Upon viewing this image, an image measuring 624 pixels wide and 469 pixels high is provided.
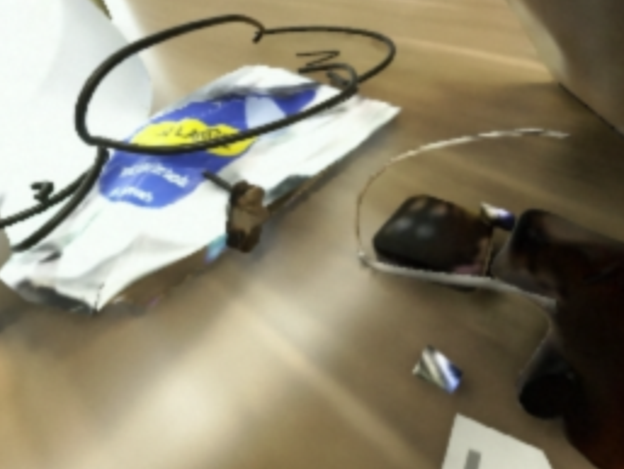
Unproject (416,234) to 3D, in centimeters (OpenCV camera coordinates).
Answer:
(6.0, 0.0, 21.5)

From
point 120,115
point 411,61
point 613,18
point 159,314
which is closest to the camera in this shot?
point 613,18

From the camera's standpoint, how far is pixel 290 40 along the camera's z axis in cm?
53.5

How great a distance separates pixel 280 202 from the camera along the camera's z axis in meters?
0.277

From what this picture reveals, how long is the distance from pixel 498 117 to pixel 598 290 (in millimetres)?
217

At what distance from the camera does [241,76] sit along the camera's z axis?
0.386 meters

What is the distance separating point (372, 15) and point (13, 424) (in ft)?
1.787

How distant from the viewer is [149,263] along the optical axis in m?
0.229

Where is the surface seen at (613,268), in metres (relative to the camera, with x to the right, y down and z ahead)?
(0.106, 0.012, 0.126)

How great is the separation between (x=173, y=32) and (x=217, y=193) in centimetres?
12.6

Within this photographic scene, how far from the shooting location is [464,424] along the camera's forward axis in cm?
15.5

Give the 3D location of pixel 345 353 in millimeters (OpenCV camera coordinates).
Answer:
(20, 57, 197)

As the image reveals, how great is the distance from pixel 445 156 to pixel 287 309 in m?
0.159

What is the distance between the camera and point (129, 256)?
9.55 inches

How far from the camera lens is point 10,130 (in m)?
0.398

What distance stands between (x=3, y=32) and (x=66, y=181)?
251 millimetres

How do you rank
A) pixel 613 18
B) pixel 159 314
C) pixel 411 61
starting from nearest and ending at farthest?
pixel 613 18
pixel 159 314
pixel 411 61

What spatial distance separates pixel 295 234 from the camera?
26.8cm

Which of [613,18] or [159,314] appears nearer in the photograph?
[613,18]

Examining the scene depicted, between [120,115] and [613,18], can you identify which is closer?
[613,18]

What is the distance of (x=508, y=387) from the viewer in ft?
0.534

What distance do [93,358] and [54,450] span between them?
0.046 metres

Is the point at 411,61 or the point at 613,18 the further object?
the point at 411,61
